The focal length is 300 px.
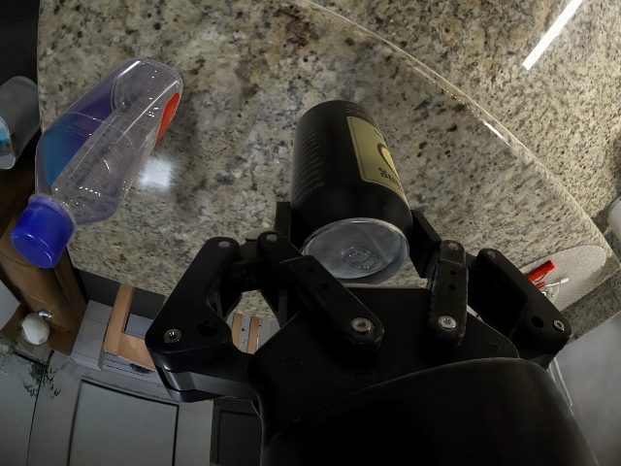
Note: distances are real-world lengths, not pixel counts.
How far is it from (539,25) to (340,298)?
0.444 meters

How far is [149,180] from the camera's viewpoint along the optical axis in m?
0.300

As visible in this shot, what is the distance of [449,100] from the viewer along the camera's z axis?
23.9 centimetres

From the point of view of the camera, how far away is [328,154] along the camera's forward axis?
0.499 ft

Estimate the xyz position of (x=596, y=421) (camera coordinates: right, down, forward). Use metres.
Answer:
(0.789, 0.521, 0.446)

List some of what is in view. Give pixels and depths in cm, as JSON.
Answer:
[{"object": "clear water bottle", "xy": [115, 122], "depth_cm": 13.9}]

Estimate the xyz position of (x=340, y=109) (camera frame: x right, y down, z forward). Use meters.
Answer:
(0.019, -0.081, 0.186)

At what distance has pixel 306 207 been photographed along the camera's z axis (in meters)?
0.138

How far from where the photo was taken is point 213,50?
20.3cm

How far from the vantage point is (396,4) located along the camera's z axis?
0.261m

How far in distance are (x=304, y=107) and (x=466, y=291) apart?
21.2 centimetres

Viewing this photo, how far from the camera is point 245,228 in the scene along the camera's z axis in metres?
0.365

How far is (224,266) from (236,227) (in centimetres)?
26.7

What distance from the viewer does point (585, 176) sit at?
1.432 feet

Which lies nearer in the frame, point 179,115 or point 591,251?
point 179,115

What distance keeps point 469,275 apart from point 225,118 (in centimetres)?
23.2

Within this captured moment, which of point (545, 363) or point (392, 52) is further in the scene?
point (392, 52)

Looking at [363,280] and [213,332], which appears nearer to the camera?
[213,332]
